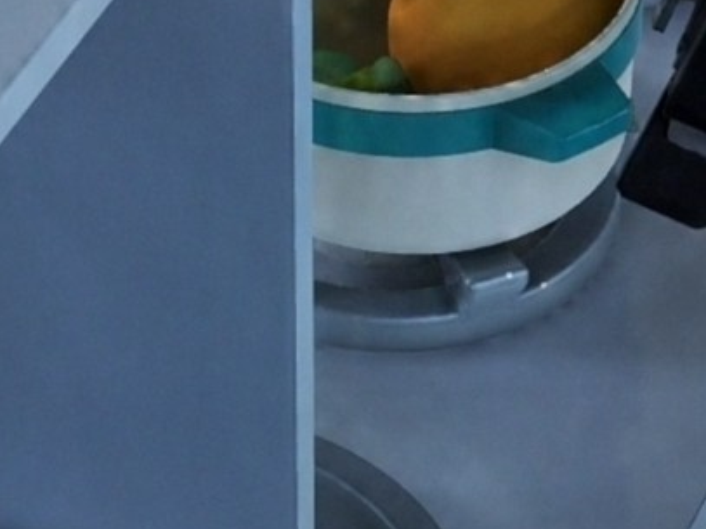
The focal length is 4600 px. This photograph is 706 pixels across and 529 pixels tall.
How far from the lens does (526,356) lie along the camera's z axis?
49.42 inches

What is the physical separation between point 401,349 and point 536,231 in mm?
65

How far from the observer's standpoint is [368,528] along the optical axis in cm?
121.1

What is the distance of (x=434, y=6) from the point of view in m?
1.242

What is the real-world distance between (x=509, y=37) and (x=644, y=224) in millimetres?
86

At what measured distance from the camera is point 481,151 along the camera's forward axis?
3.998ft

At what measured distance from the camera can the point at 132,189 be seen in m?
0.891

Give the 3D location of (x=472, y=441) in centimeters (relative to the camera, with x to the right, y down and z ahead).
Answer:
(3.2, 4.7, 122.9)

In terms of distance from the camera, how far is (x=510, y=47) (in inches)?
48.88

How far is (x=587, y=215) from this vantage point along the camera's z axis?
128.3 centimetres

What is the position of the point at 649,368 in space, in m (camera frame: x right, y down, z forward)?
(0.080, 0.028, 1.252)

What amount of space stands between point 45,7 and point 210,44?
118 millimetres

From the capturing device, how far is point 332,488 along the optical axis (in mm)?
1217

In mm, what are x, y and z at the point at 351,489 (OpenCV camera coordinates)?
(0, 59, 1212)

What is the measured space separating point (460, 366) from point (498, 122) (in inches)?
3.07

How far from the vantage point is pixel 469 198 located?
4.029 feet

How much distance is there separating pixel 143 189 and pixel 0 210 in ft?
0.115
